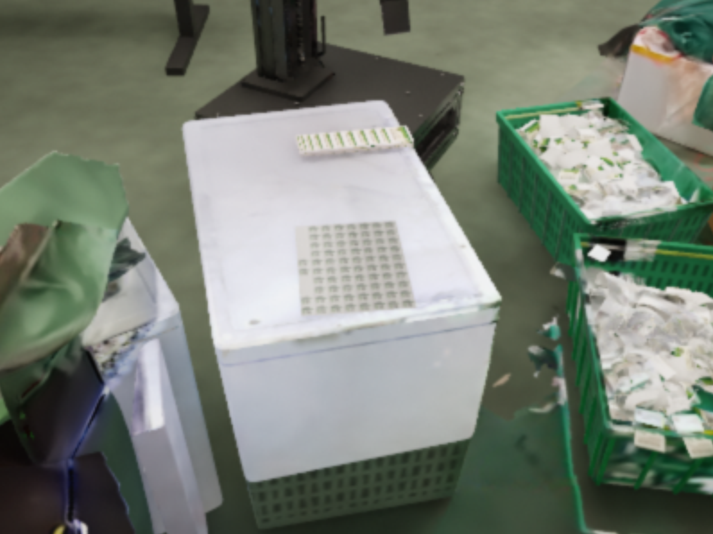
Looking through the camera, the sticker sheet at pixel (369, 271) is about 3 ft away.
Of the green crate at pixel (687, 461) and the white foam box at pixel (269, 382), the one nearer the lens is the white foam box.
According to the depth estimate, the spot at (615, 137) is 7 ft from the camera.
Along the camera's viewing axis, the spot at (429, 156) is 6 ft out.
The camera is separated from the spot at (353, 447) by 4 ft.
